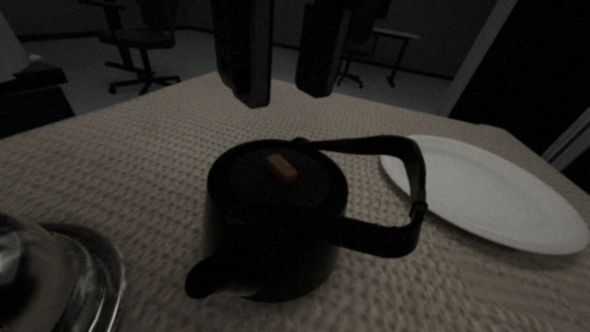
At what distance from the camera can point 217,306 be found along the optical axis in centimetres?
11.4

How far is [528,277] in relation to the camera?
0.154 m

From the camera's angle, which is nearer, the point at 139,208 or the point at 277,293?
the point at 277,293

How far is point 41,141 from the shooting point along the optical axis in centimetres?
18.9

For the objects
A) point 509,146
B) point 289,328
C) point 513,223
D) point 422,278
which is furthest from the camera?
point 509,146

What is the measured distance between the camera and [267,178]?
12.0 centimetres

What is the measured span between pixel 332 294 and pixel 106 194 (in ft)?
0.578

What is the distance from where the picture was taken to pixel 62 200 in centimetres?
15.0

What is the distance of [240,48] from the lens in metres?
0.072

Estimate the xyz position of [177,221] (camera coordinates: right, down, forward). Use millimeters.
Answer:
(-83, 40, 151)

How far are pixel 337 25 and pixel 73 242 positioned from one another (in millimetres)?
177

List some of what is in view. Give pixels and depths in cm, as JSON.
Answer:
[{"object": "white plate", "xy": [487, 190], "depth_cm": 23.1}, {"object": "black kettle", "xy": [248, 255], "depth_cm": 9.9}]

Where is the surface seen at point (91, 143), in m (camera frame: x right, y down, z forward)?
(-0.189, -0.021, 0.199)

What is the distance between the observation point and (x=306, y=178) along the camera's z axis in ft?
0.408

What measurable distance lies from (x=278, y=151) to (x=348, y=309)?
0.102 meters

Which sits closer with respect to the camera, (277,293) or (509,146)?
(277,293)

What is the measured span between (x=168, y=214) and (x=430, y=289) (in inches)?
7.28

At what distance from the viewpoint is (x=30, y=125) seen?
0.934 feet
